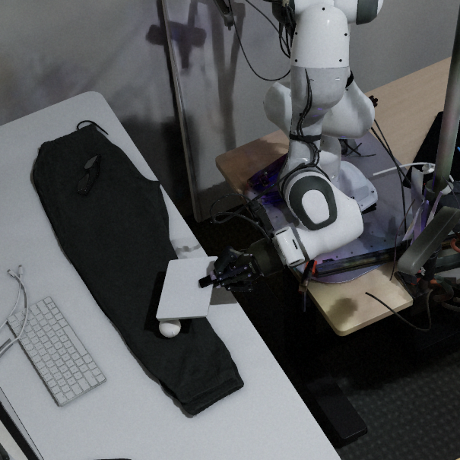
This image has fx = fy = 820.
How far away from the viewer does the black trousers sit? Approx. 2.00 m.
Would you mind estimating how wide the white keyboard is? Approx. 0.11 m.
What is the distance between the black trousers at pixel (109, 228) and the white keyboard at pixel (61, 370), measured point to point? Approx. 0.40 m.
Using depth, how far is the white rectangular slab at pixel (175, 293) from the eyeglasses at pixel (84, 182)? Approx. 0.48 m.
